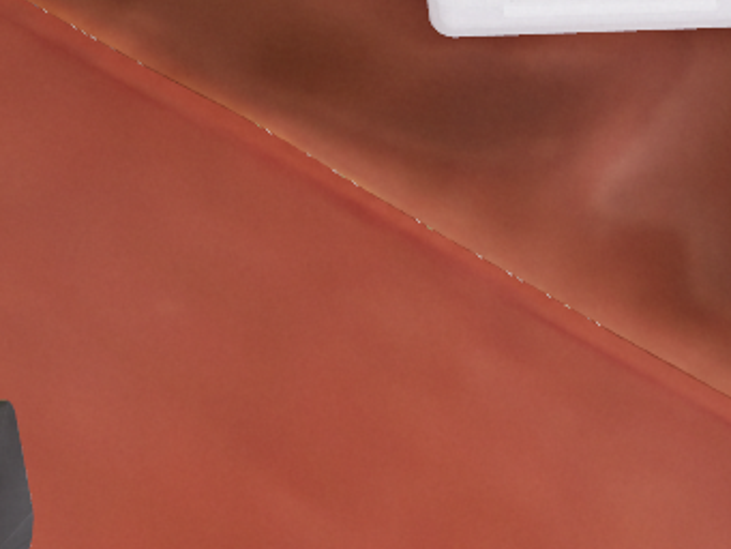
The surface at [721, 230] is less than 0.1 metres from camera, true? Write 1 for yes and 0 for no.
0
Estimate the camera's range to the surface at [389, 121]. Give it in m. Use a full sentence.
The camera sees the surface at [389, 121] at a depth of 0.206 metres.
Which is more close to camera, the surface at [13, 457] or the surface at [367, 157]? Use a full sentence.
Measured from the camera, the closer of the surface at [13, 457] and the surface at [367, 157] is the surface at [13, 457].
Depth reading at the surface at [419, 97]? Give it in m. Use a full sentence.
The surface at [419, 97] lies at roughly 0.208 metres from the camera.
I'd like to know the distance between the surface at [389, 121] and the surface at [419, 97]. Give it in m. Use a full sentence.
As the crow flies, the surface at [389, 121] to the surface at [419, 97] is 0.007 metres.
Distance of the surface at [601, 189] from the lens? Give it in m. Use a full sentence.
Along the camera's viewing axis, the surface at [601, 189] is 0.203 metres out.
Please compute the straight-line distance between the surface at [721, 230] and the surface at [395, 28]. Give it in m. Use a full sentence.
Going straight from the surface at [721, 230] to the surface at [395, 28] covers 0.062 metres.
